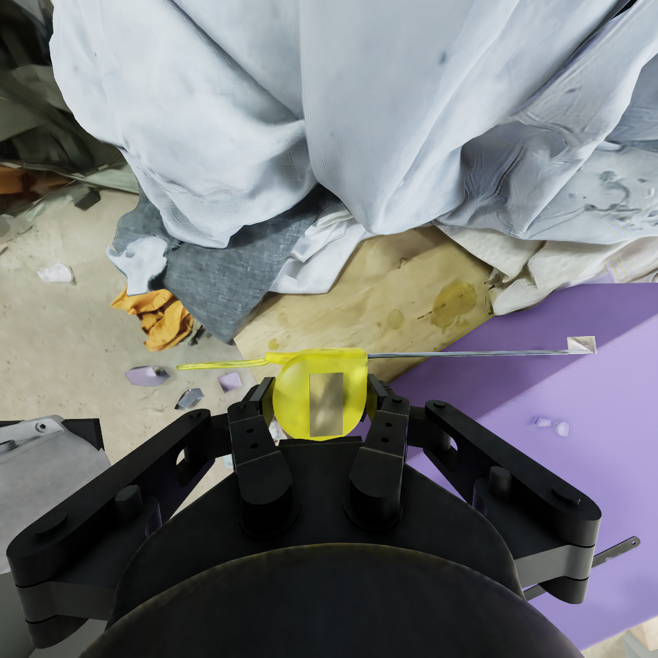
Prompt: If you measured from the camera, would the dark grey fabric located at x=222, y=286 or the yellow tape measure located at x=327, y=377 be closer? Tell me briefly.
Response: Looks like the yellow tape measure.

Prompt: Distance of the thin metal blade located at x=625, y=547 from the lens? A rough figure will do. Tell me briefly.
Response: 0.20 m from the camera.

Prompt: The grey-green cloth located at x=108, y=177 is how far from the camera? A rough figure will do. Tell me briefly.
Response: Somewhere near 0.90 m.

Prompt: Is pixel x=148, y=192 nearer the camera than the small pale purple chunk located at x=135, y=377, or is it the reverse? Answer in a sentence.
Response: Pixel x=148, y=192 is the nearer one.

